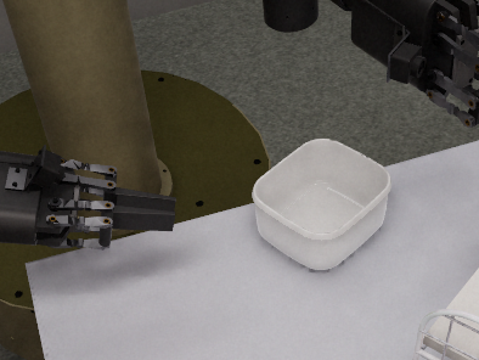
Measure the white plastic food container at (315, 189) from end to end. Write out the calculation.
Actual size ≈ 13.7 cm
Edge pixels: (272, 245), (370, 158)
Size in the image = √((370 - 272)² + (245 - 158)²) = 131 px
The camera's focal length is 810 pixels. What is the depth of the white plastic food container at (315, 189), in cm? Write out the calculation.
Distance = focal length · actual size / size in the image = 810 · 13.7 / 131 = 84.7 cm
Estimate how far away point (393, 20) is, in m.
0.679
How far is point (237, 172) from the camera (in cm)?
133.1
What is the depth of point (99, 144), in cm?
114.2
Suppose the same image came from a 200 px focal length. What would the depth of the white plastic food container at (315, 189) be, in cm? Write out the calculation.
Distance = focal length · actual size / size in the image = 200 · 13.7 / 131 = 20.9 cm
